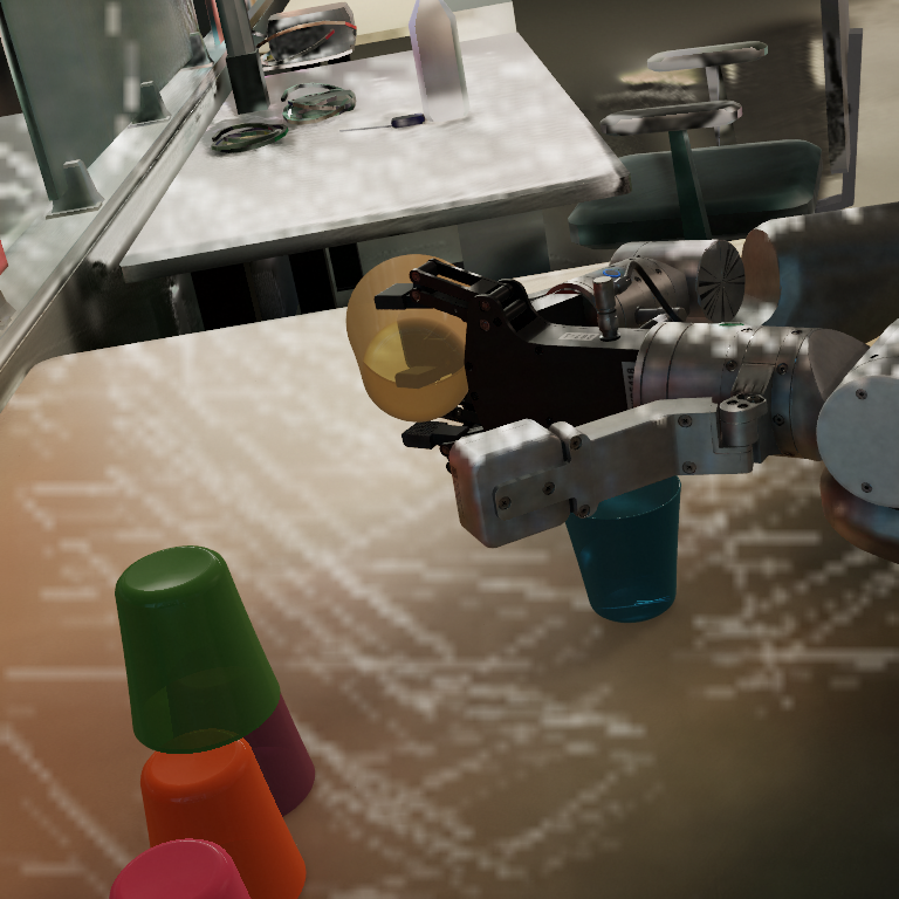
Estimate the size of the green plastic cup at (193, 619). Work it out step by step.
Actual span ≈ 10.4 cm
Edge pixels: (184, 545), (211, 749)
Span in pixels = sqrt((211 - 184)^2 + (749 - 545)^2) = 206 px
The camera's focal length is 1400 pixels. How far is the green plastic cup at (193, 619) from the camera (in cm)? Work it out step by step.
Distance = focal length * actual span / span in pixels = 1400 * 10.4 / 206 = 70.7 cm
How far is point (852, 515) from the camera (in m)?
0.588
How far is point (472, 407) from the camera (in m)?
0.841
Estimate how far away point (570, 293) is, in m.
0.880
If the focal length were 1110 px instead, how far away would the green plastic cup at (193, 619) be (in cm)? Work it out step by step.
Distance = focal length * actual span / span in pixels = 1110 * 10.4 / 206 = 56.0 cm
